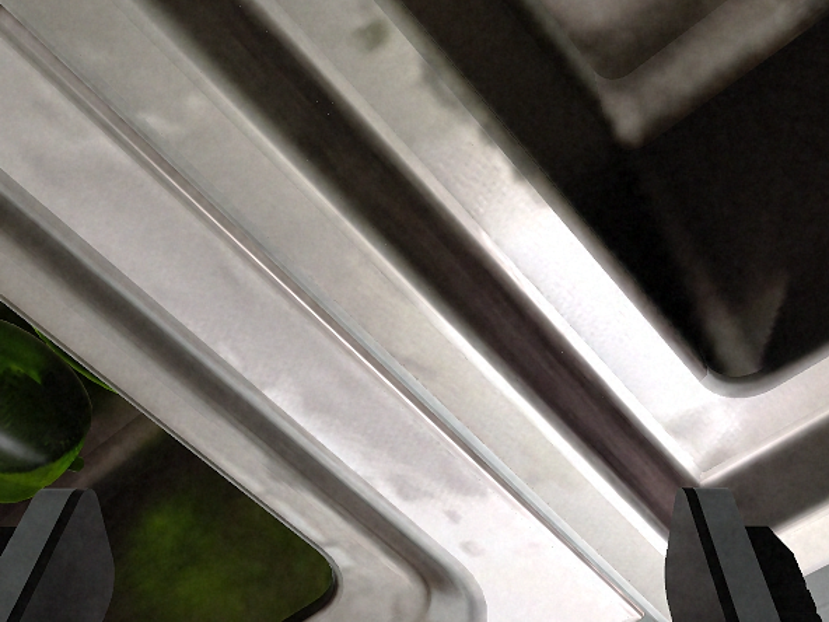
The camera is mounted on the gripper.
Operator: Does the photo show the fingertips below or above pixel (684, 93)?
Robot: In the photo, the fingertips are below pixel (684, 93).
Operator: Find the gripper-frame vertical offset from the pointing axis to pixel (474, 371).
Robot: For the arm to point straight at pixel (474, 371), its up/down shift in gripper coordinates is 50 mm down.
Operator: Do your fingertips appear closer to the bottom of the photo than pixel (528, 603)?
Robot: No.
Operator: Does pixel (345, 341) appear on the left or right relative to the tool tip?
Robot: Measured against the claw, pixel (345, 341) lies left.
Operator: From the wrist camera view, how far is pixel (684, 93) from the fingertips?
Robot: Pixel (684, 93) sits 354 mm from the gripper's fingertips.
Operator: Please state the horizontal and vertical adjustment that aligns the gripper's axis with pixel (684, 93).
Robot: The sideways and vertical offset from the gripper's axis to pixel (684, 93) is 124 mm right and 44 mm down.
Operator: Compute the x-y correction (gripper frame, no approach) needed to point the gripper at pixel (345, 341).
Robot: In the gripper's frame, pointing the fingers straight at pixel (345, 341) calls for a shift of 19 mm left and 39 mm down.
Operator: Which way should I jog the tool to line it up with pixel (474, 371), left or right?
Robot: To line up with pixel (474, 371), the gripper must shift right.
